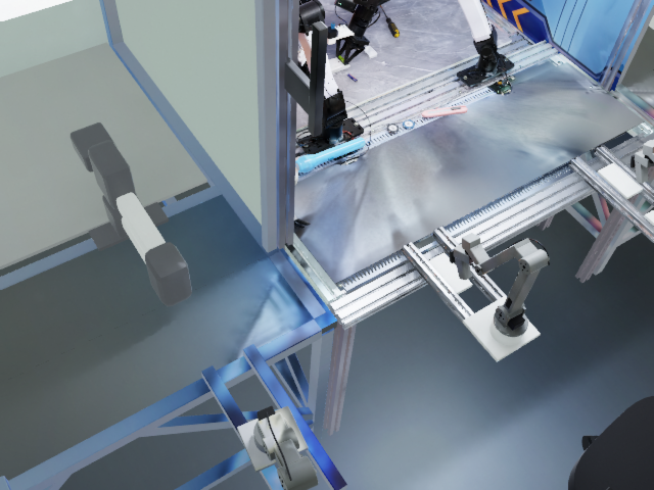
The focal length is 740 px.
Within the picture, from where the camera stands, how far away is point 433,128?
2.275 meters

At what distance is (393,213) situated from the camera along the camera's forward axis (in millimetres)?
2050

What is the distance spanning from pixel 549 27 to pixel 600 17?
22.7 centimetres

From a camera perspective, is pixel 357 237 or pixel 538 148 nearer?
pixel 357 237

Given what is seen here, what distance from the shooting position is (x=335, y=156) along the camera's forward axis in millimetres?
2149

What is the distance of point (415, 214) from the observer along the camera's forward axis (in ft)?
6.726

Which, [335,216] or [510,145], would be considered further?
[510,145]

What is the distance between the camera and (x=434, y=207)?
81.48 inches

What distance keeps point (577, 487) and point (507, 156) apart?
3.117 ft

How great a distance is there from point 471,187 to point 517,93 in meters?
0.470

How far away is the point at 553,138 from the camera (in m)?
2.266

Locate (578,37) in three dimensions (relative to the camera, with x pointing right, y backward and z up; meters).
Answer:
(0.839, -2.450, 0.693)

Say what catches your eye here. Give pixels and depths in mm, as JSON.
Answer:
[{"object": "light blue cylinder", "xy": [315, 160], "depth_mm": 2113}]

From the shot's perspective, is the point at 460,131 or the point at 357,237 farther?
the point at 460,131

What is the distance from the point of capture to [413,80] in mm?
2411

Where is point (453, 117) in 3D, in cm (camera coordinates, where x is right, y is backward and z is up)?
(39.6, -230.8, 39.9)

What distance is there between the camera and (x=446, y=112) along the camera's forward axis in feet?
7.544

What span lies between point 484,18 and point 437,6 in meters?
0.436
